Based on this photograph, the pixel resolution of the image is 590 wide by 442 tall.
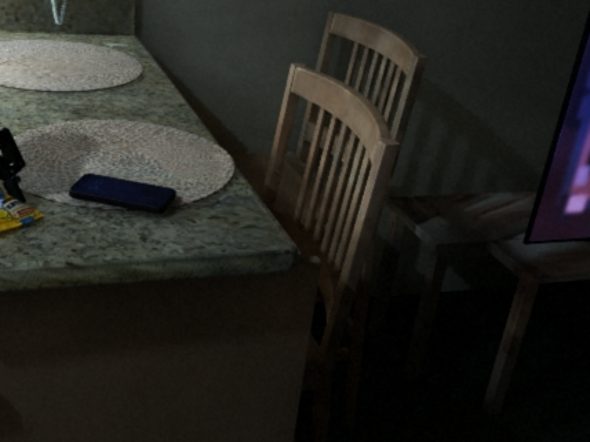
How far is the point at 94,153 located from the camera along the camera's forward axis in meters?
1.334

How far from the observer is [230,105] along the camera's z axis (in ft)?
7.499

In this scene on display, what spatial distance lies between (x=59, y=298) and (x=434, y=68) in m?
1.678

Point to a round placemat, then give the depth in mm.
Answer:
(98, 75), 1732 mm

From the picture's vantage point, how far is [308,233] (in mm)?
1649

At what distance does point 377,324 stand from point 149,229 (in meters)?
1.724

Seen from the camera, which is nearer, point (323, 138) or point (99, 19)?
point (99, 19)

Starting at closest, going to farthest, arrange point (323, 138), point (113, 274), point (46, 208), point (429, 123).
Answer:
point (113, 274)
point (46, 208)
point (323, 138)
point (429, 123)

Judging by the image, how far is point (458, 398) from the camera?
8.178 ft

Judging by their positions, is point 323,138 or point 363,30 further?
point 323,138

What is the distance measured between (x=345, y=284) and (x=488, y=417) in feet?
4.116

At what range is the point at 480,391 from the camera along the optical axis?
2540mm

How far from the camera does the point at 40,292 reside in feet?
3.405

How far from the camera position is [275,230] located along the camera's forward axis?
1.163m

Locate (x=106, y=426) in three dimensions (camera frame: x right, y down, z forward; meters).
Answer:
(-0.275, 0.300, 1.168)

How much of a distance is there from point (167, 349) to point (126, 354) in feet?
0.193

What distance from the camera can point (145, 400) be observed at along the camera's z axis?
1171mm

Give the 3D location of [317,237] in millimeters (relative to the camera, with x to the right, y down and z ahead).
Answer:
(44, 33, 1610)

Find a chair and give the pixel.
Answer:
[339, 285]
